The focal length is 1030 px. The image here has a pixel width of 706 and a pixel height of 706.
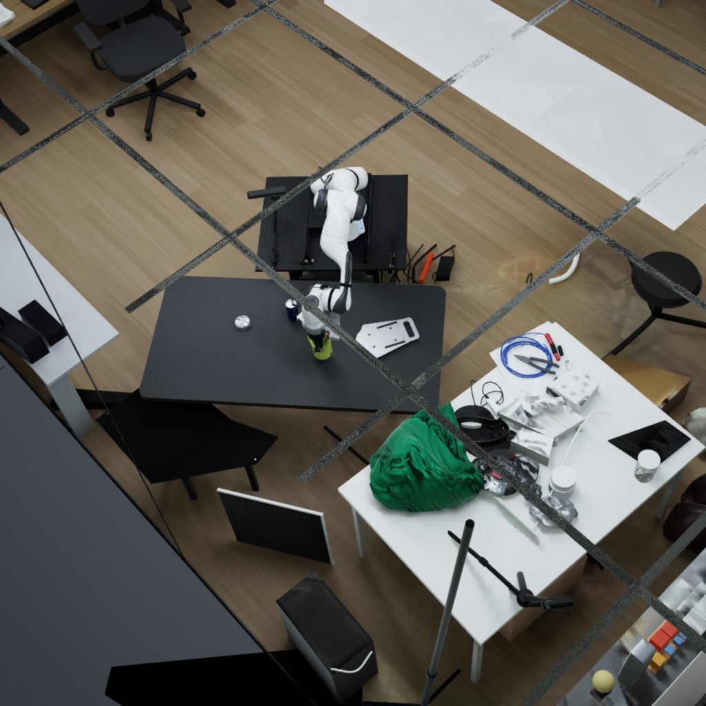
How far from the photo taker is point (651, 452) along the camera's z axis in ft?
13.343

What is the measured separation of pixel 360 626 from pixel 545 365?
1372 millimetres

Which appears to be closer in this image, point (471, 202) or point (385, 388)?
point (385, 388)

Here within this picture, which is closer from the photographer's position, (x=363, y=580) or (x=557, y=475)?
(x=557, y=475)

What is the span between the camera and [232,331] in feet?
15.338

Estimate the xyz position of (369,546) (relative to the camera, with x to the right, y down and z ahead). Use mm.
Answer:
(79, 904, 4794)

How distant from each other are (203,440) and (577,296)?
223.0cm

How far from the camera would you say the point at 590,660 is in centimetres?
442.8

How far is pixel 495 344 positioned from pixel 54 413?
90.83 inches

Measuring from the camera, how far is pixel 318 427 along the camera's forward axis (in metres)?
5.171

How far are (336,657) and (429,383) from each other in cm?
120.6

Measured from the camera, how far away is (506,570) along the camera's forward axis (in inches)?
156.51

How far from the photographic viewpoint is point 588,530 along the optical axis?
4.044 meters

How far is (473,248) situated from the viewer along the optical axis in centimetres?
575.0

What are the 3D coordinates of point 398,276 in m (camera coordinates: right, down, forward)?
(0.250, -0.425, 5.678)

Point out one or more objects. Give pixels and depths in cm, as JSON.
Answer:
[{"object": "silver metal plate", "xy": [383, 345], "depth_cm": 455.3}, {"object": "green cloth", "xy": [427, 471], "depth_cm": 397.6}]

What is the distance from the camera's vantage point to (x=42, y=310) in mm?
4896
